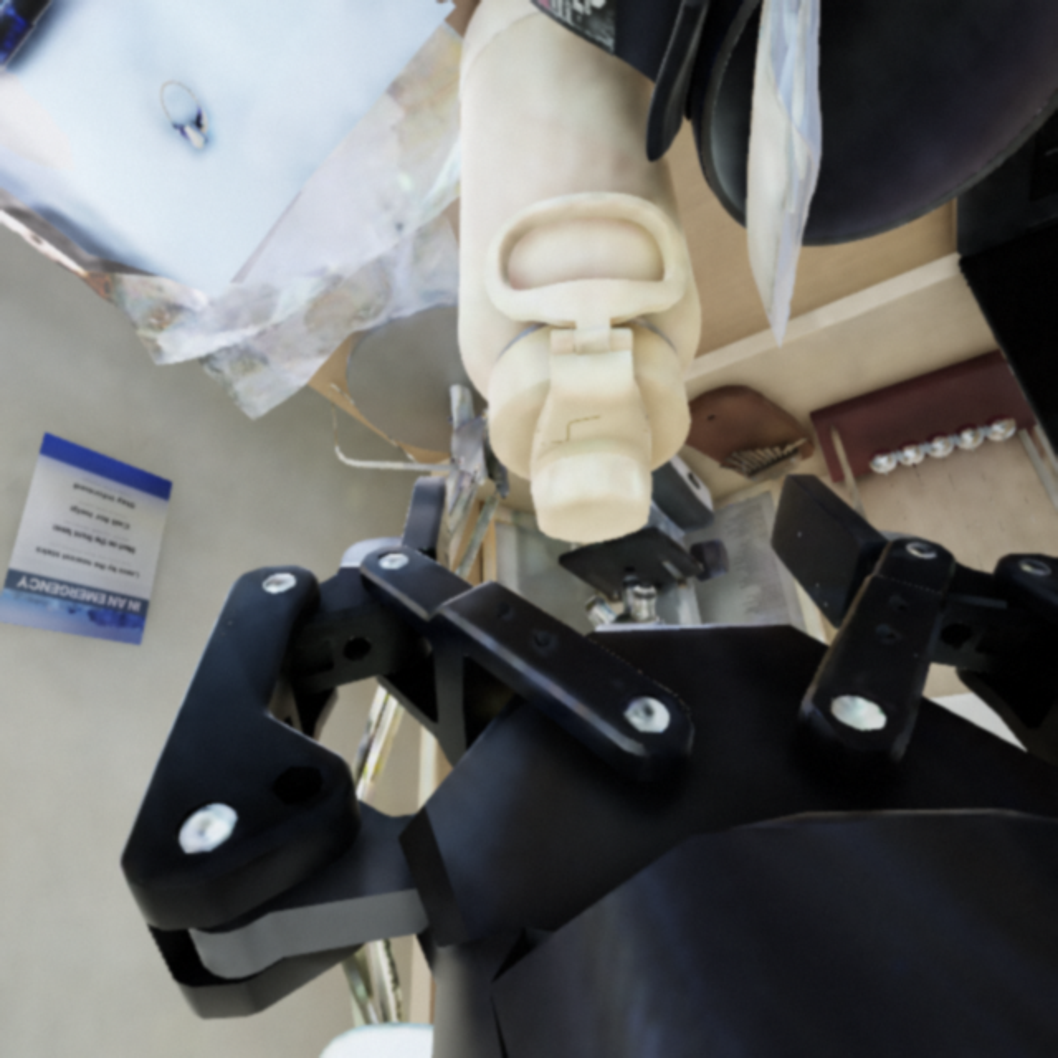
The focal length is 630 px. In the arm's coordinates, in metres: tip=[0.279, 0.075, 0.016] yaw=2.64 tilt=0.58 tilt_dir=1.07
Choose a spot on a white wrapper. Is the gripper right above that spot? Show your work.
White wrapper: pixel (794, 28)
Spot straight below the gripper: (596, 396)
Gap right in the image ≈ 0.046 m
Gap up in the image ≈ 0.068 m
Image right, in the arm's axes = (cos(yaw), sin(yaw)) = (cos(2.64), sin(2.64)) = (-0.877, 0.481)
Image up, in the arm's axes = (-sin(yaw), cos(yaw)) = (-0.481, -0.877)
Move = gap right × image right + gap up × image up = 0.046 × (-0.877, 0.481) + 0.068 × (-0.481, -0.877) = (-0.073, -0.038) m
Target = tip + move = (0.279, 0.075) + (-0.073, -0.038) = (0.206, 0.037) m
Distance to move = √((-0.073)² + (-0.038)²) = 0.082 m
Lined up (within 0.02 m)? 0.082 ≥ 0.02, so no
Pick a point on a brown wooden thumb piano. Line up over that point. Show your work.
Brown wooden thumb piano: pixel (728, 437)
Spot straight below the gripper: (596, 396)
Gap right in the image ≈ 0.182 m
Gap up in the image ≈ -0.309 m
Image right, in the arm's axes = (cos(yaw), sin(yaw)) = (cos(2.64), sin(2.64)) = (-0.877, 0.481)
Image up, in the arm's axes = (-sin(yaw), cos(yaw)) = (-0.481, -0.877)
Move = gap right × image right + gap up × image up = 0.182 × (-0.877, 0.481) + (-0.309) × (-0.481, -0.877) = (-0.011, 0.359) m
Target = tip + move = (0.279, 0.075) + (-0.011, 0.359) = (0.268, 0.434) m
Distance to move = √((-0.011)² + 0.359²) = 0.359 m
Lined up to begin with (within 0.02 m)? 0.359 ≥ 0.02, so no
